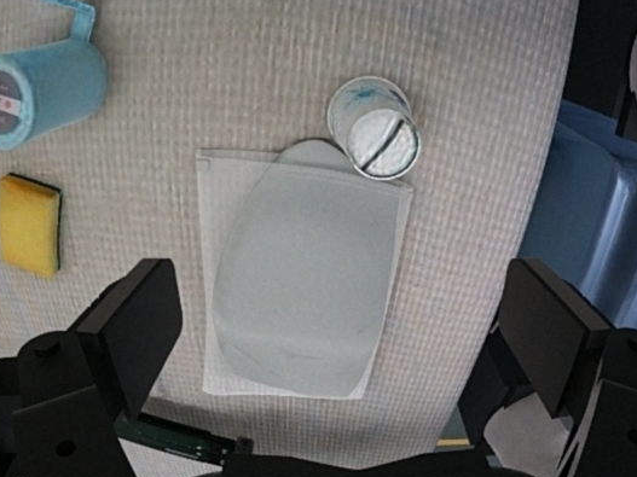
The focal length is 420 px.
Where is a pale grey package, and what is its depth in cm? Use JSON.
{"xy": [272, 232], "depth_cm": 34.1}
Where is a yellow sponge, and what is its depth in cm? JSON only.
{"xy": [22, 246], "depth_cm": 34.8}
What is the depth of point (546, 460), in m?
0.418
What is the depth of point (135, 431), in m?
0.461
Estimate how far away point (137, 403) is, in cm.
7.4
